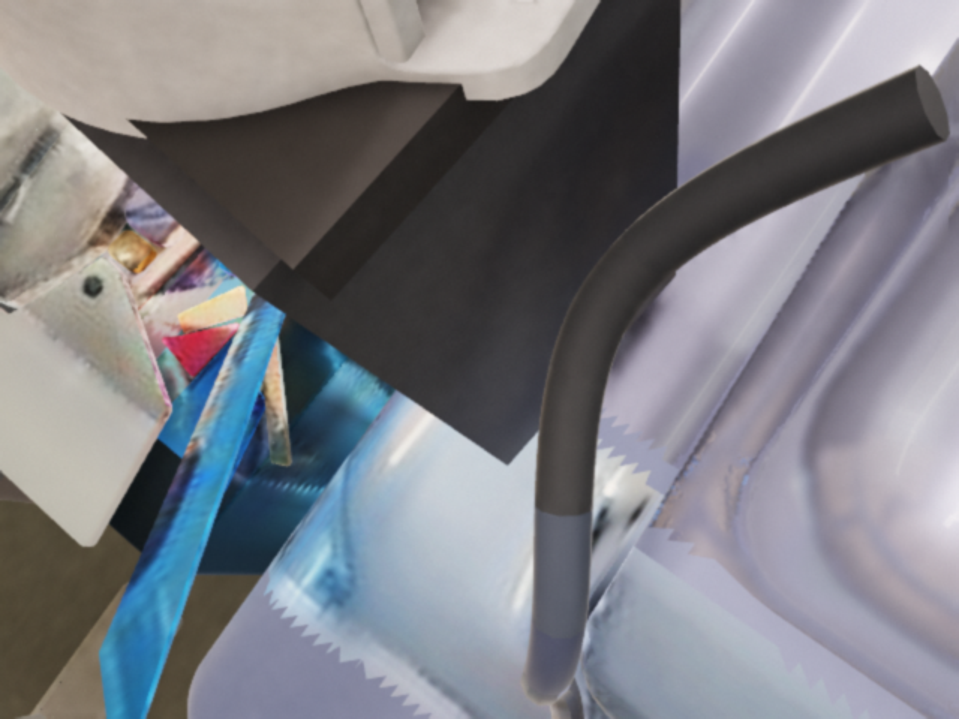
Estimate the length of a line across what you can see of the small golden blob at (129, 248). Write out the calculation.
Actual span ~ 3.0 cm
Edge pixels: (117, 236), (147, 266)
Span in the image = sqrt((147 - 117)**2 + (266 - 236)**2) = 42 px
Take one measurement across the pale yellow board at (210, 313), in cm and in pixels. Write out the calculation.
Actual span ~ 5.0 cm
Edge pixels: (181, 326), (245, 299)
Span in the image = sqrt((245 - 181)**2 + (326 - 299)**2) = 69 px
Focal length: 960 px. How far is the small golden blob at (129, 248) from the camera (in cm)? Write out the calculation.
Distance = focal length * actual span / span in the image = 960 * 3.0 / 42 = 68.6 cm
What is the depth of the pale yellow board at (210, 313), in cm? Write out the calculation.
Distance = focal length * actual span / span in the image = 960 * 5.0 / 69 = 69.6 cm
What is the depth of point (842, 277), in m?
0.255
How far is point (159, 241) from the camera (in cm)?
65.5
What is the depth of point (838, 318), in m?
0.258
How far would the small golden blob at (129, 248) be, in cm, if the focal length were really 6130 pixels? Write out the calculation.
Distance = focal length * actual span / span in the image = 6130 * 3.0 / 42 = 437.9 cm
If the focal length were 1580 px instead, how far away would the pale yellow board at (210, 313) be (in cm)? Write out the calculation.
Distance = focal length * actual span / span in the image = 1580 * 5.0 / 69 = 114.5 cm
